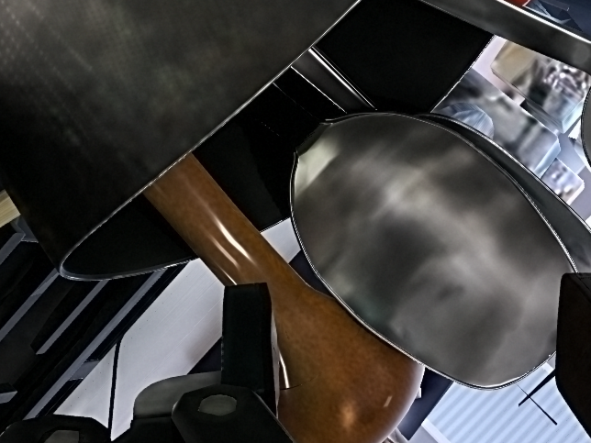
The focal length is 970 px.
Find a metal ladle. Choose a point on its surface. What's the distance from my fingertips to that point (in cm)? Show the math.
Where the fingertips would meet: at (412, 326), depth ≈ 16.7 cm
Metal ladle: at (418, 242), depth ≈ 31.2 cm
Forward = object depth - fingertip depth = 31.2 - 16.7 = 14.5 cm
Right of the fingertips ≈ 2.6 cm
Down from the fingertips ≈ -0.4 cm
Total distance = √(forward² + right² + down²) = √(14.5² + 2.6² + (-0.4)²) = 14.7 cm
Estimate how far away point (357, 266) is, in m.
0.315
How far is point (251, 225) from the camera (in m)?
0.301
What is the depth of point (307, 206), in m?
0.311
